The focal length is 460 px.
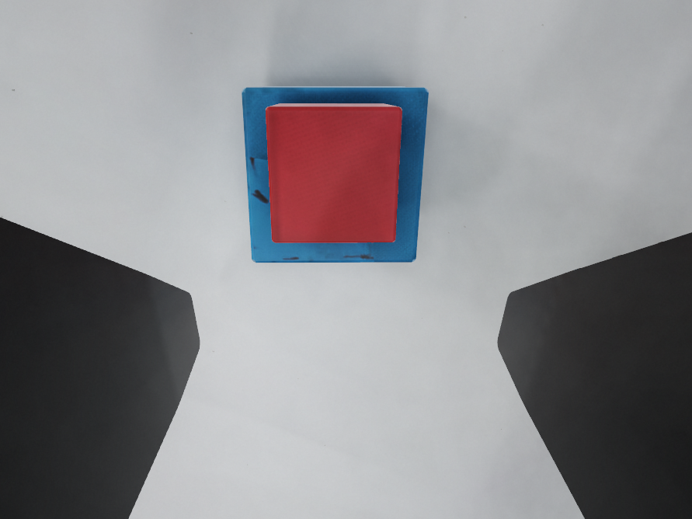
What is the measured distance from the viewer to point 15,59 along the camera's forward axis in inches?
6.32

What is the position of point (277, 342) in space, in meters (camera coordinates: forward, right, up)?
(0.204, -0.030, -0.037)

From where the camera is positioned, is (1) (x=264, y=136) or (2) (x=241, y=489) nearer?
(1) (x=264, y=136)

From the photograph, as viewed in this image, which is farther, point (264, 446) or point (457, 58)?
point (264, 446)

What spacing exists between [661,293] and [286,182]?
0.242 feet

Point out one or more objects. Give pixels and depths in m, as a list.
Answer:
- red block (335, 185): 0.101 m

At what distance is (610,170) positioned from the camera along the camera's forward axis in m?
0.18

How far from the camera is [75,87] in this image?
0.17 meters

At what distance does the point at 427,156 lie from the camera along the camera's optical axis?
0.18 m

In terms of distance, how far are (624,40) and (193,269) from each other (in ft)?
0.60

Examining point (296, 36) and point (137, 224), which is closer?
point (296, 36)

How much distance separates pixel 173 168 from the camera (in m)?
0.18

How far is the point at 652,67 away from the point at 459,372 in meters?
0.14

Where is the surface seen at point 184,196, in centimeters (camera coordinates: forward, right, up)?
(18.0, -6.3, 2.4)

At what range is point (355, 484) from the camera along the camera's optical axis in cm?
23.4

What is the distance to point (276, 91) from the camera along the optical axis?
4.78 inches

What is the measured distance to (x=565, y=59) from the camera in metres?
0.17

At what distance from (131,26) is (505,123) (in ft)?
0.45
